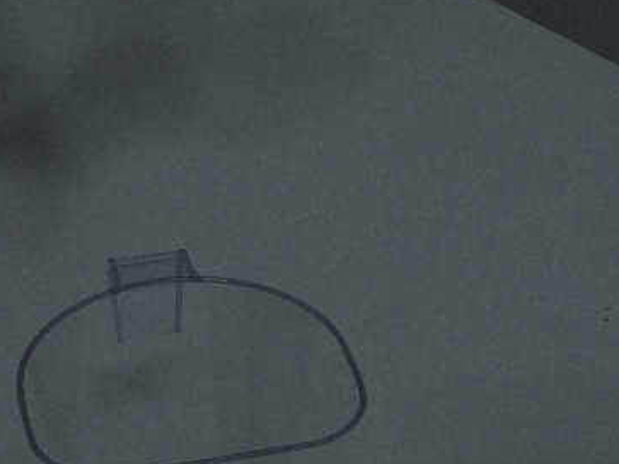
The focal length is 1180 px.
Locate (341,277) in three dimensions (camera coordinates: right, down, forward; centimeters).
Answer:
(1.1, 1.6, 40.8)

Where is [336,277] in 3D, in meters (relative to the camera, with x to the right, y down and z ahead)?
(0.009, 0.016, 0.408)

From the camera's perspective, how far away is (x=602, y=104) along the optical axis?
1.718ft

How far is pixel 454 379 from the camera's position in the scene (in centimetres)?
36.5

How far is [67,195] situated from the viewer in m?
0.446

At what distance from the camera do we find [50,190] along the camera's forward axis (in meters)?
0.449

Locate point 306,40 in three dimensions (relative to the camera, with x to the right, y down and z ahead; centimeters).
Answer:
(-0.2, -9.0, 57.1)

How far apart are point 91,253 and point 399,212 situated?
0.116 metres

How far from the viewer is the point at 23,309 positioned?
0.385 metres

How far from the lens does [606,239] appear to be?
434 mm

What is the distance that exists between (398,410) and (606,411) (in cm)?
6.2

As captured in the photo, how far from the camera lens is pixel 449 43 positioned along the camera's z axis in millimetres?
572

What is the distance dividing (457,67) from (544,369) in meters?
0.214

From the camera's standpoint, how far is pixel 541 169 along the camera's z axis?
47.5cm

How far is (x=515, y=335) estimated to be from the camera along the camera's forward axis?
15.15 inches
